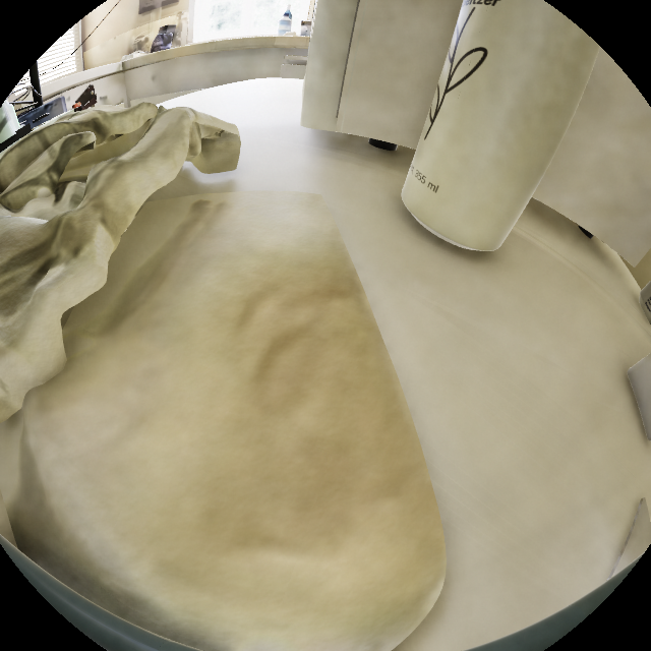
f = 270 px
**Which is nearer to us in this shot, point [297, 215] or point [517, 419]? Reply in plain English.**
Of point [297, 215] and point [517, 419], nearest the camera position is point [517, 419].

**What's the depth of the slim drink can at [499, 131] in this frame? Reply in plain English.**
The slim drink can at [499, 131] lies at roughly 6.1 centimeters from the camera.

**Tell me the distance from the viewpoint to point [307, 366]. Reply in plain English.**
Point [307, 366] is at a depth of 6.4 centimeters.

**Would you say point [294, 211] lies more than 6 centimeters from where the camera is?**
Yes

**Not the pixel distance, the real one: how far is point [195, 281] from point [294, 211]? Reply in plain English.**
In the real scene, point [195, 281] and point [294, 211] are separated by 5.1 centimeters, point to point.

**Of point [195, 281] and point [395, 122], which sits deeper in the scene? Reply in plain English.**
From the camera's viewpoint, the farther of point [195, 281] and point [395, 122] is point [395, 122].

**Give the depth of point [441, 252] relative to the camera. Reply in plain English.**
From the viewpoint of this photo, point [441, 252] is 10.4 centimeters away.

